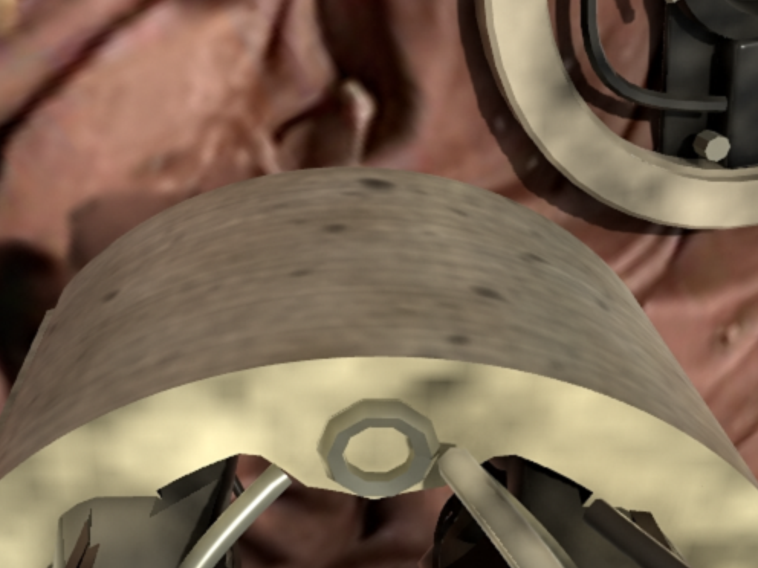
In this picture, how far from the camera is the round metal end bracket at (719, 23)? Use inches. 6.6
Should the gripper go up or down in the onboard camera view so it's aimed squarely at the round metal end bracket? up
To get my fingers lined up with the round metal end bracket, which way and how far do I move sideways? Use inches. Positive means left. -2.9
